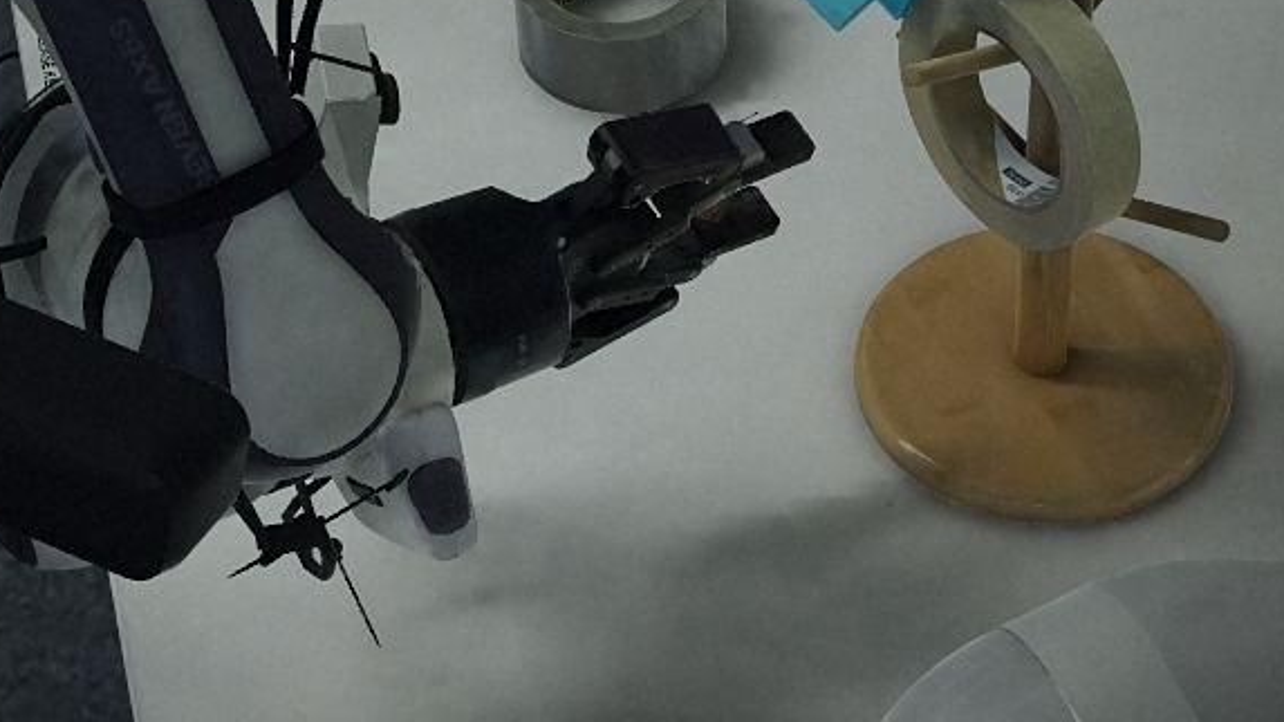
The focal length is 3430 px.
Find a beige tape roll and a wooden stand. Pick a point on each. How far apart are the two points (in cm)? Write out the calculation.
Beige tape roll: pixel (1034, 5), depth ≈ 130.7 cm
Wooden stand: pixel (1105, 422), depth ≈ 147.0 cm
Offset in the image plane ≈ 17.8 cm
Depth offset = 147.0 - 130.7 = 16.3 cm
Total distance = sqrt(offset in the image plane^2 + depth offset^2) = sqrt(17.8^2 + 16.3^2) = 24.1 cm
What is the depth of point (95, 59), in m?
1.03
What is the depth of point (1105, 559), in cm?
143.9
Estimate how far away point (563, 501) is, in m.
1.48
